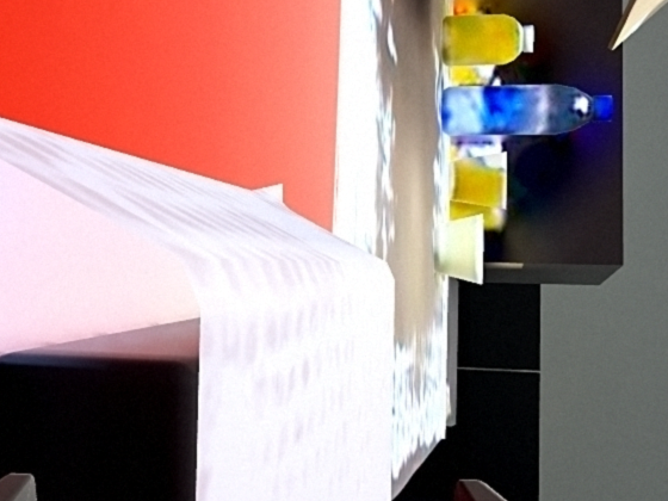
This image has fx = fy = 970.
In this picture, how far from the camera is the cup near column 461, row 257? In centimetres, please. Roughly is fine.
I'd say 110 centimetres.

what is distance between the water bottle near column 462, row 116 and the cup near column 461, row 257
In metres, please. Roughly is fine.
Estimated: 0.20 metres.

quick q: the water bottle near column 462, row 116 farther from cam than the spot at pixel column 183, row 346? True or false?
True.

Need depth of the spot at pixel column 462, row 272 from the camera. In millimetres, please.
About 1114 millimetres from the camera.

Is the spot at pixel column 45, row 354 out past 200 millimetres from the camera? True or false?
False.

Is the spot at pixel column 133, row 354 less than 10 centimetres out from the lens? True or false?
False.

